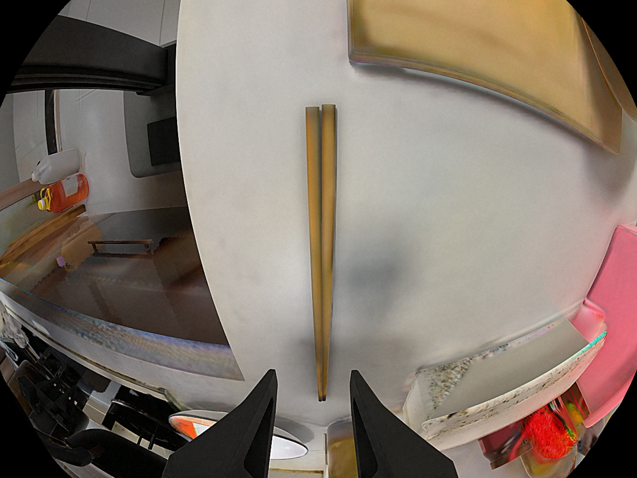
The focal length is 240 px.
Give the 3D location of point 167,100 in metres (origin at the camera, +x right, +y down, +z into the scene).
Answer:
(-0.477, -0.437, 0.556)

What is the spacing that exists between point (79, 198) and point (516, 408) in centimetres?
163.7

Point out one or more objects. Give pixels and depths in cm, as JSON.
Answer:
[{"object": "light brown wooden chopstick", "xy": [310, 137], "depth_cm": 9.9}, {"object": "white plastic jug", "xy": [61, 167], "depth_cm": 64.7}]

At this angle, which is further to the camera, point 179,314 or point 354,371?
point 179,314

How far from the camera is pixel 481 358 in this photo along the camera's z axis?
0.179 metres

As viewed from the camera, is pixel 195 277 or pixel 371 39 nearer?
pixel 371 39

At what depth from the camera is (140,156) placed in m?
0.627

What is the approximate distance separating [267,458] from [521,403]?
0.717 ft

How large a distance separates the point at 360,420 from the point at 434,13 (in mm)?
192

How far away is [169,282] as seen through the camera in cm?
39.1

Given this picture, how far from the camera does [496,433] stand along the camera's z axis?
6.86 inches

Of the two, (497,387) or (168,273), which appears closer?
(497,387)

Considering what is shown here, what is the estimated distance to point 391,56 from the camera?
74 millimetres

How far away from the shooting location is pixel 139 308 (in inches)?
12.46

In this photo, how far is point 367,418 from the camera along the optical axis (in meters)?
0.071

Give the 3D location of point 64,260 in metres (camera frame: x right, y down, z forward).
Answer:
(-0.797, 0.066, 0.433)

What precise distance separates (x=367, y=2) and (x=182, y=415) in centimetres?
38.1

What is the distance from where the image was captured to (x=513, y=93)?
0.077m
